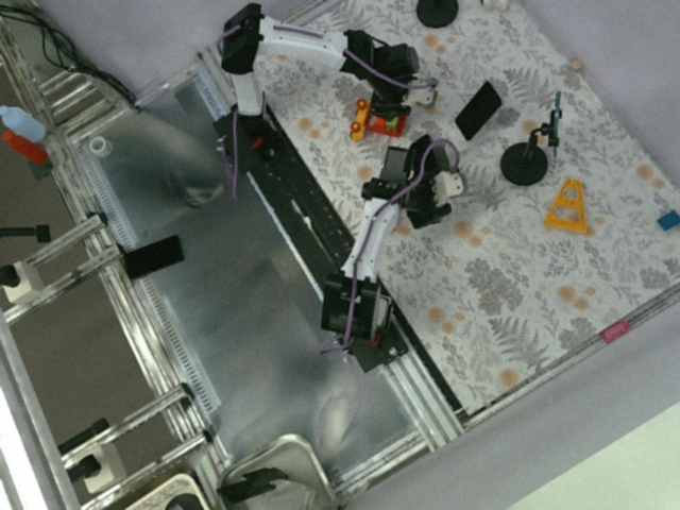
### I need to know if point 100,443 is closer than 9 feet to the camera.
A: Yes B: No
A

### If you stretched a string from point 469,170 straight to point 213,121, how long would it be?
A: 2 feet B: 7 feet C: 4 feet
A

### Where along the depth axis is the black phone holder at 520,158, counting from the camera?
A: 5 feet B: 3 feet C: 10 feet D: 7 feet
A

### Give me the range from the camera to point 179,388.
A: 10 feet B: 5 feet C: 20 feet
B

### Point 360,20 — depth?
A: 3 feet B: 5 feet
B

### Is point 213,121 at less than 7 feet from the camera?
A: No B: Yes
B

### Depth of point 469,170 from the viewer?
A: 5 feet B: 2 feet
A

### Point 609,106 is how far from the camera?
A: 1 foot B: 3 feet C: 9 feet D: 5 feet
D

